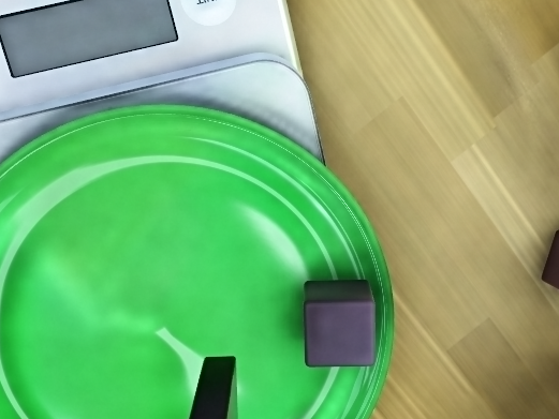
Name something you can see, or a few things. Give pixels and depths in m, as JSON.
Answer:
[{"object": "purple cube", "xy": [353, 333], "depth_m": 0.224}]

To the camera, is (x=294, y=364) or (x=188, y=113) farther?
(x=294, y=364)

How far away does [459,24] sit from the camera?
26.8cm

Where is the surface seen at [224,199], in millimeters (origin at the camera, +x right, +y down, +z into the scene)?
(-21, -4, 239)

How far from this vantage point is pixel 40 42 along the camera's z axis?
23.3cm

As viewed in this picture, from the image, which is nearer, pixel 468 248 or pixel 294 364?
pixel 294 364

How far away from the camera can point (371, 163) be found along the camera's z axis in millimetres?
275

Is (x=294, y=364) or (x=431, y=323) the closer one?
(x=294, y=364)

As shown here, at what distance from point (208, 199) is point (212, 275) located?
0.029 m

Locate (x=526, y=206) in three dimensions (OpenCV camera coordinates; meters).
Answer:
(0.114, -0.001, 0.287)

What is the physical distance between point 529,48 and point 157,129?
0.167 m

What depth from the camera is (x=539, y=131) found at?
281 millimetres

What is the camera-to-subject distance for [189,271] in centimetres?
23.9

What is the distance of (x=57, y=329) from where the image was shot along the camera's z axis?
23.9 centimetres

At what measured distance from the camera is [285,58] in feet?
0.800

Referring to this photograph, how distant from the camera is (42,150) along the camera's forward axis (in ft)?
0.723

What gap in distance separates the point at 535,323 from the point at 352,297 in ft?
0.407

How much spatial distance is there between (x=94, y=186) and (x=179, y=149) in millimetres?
34
